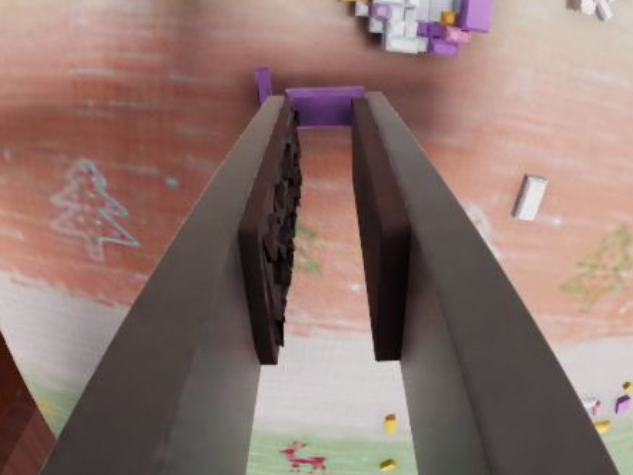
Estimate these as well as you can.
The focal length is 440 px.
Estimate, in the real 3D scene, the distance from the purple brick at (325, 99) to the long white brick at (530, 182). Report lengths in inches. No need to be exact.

3 in

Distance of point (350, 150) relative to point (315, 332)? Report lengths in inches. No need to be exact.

3 in

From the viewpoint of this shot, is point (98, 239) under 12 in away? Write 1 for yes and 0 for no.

1

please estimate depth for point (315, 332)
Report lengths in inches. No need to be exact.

7 in

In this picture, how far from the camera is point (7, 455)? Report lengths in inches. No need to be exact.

19 in

